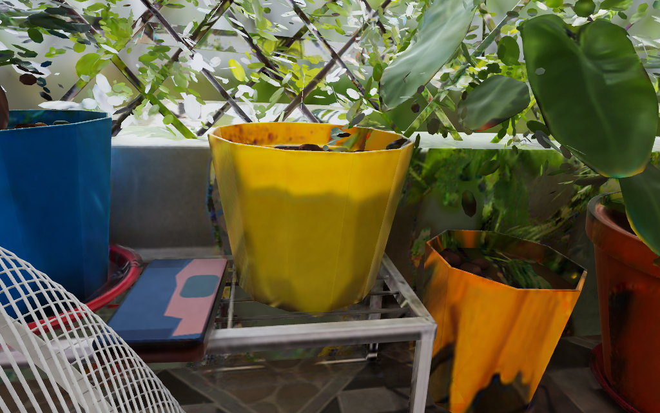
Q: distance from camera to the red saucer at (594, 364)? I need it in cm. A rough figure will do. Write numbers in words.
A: fifty-eight centimetres
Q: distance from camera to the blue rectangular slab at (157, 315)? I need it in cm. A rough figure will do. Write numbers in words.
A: thirty-five centimetres
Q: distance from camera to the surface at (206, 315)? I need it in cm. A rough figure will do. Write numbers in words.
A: thirty-six centimetres
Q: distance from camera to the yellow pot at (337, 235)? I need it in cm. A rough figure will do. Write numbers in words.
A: thirty-seven centimetres
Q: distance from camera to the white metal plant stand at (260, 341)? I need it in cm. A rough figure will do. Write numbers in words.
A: thirty-seven centimetres
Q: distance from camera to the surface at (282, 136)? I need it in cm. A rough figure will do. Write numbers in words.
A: fifty-two centimetres
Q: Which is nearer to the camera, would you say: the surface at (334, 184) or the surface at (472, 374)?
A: the surface at (334, 184)
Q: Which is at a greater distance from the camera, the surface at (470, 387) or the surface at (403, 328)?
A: the surface at (470, 387)
